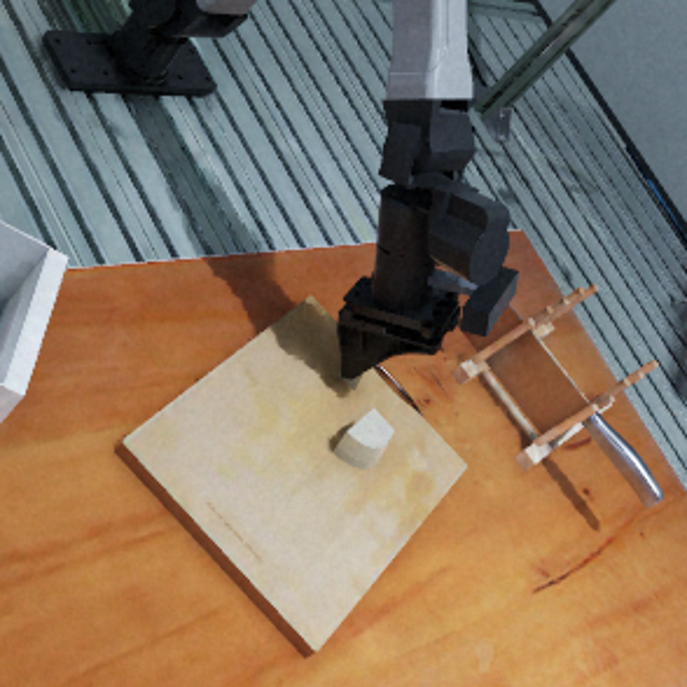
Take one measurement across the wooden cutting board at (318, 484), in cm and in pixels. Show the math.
True span ≈ 24.0 cm
Edge pixels: (212, 370), (390, 562)
Span in the image = √((390 − 212)² + (562 − 370)²) = 262 px
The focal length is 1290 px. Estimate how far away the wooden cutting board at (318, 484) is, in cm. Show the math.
Depth = focal length × true span ÷ span in the image = 1290 × 24.0 ÷ 262 = 118.2 cm
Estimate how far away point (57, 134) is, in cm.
126.6
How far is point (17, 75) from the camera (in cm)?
127.7
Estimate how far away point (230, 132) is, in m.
1.44
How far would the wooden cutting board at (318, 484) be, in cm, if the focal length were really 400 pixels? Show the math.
Depth = focal length × true span ÷ span in the image = 400 × 24.0 ÷ 262 = 36.6 cm
